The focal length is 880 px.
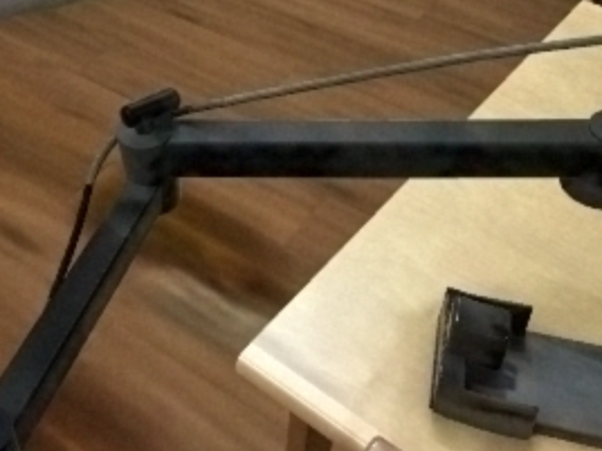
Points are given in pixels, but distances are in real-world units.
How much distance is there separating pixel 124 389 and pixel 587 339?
0.98 meters

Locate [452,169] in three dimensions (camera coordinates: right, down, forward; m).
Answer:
(0.086, -0.034, 0.529)

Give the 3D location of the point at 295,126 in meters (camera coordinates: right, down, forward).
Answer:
(-0.004, -0.058, 0.518)

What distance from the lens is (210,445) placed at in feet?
5.13

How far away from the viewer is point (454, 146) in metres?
0.52

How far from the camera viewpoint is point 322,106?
2194 millimetres

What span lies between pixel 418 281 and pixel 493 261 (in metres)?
0.08

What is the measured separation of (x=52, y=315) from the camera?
0.45 metres

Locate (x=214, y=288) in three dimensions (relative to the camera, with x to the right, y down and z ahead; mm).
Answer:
(-177, 125, 1793)

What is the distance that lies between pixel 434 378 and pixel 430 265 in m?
0.13

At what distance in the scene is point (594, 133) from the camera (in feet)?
1.72

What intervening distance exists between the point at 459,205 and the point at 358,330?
202 millimetres

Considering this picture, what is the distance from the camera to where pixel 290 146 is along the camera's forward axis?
0.51 metres

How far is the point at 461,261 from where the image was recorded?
2.997 ft

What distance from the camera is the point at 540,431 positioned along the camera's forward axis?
31.10 inches

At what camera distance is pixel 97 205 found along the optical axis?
192.2cm

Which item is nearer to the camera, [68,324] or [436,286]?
[68,324]

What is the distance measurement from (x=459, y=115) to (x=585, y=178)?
1687 mm

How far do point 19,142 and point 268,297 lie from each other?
741 millimetres
